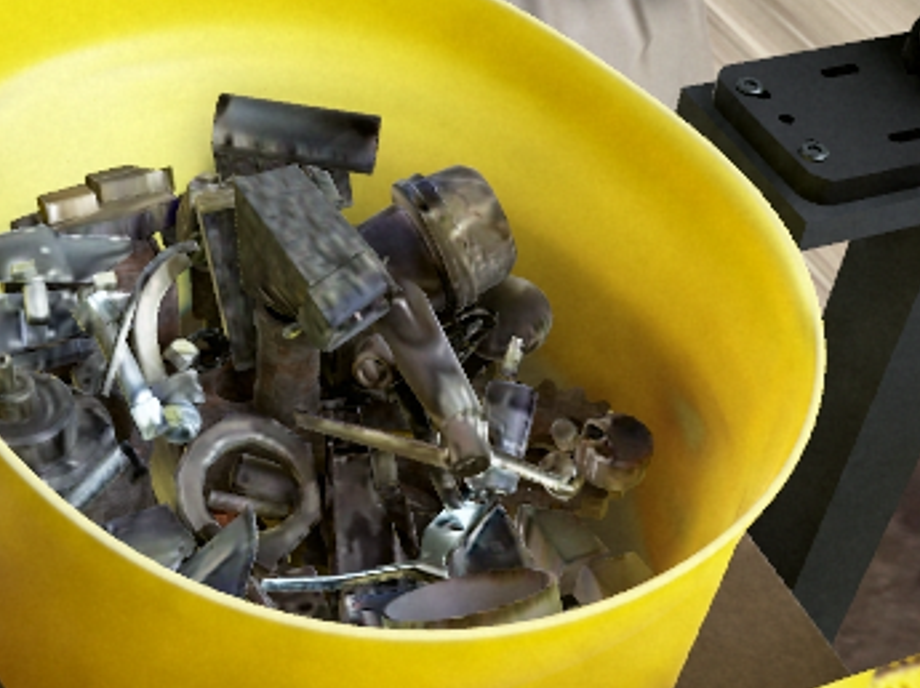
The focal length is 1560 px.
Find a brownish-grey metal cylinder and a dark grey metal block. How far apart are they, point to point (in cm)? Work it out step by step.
Brownish-grey metal cylinder: at (438, 260), depth ~ 47.9 cm
Dark grey metal block: at (308, 244), depth ~ 44.9 cm
Gap in the image plane ~ 3.9 cm
Depth gap = 47.9 - 44.9 = 3.0 cm
Distance = sqrt(gap in the image plane**2 + depth gap**2) = sqrt(3.9**2 + 3.0**2) = 4.9 cm
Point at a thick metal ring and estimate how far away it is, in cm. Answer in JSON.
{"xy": [297, 462], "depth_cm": 48.0}
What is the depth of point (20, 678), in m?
0.430
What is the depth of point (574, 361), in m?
0.535
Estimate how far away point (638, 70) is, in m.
1.528
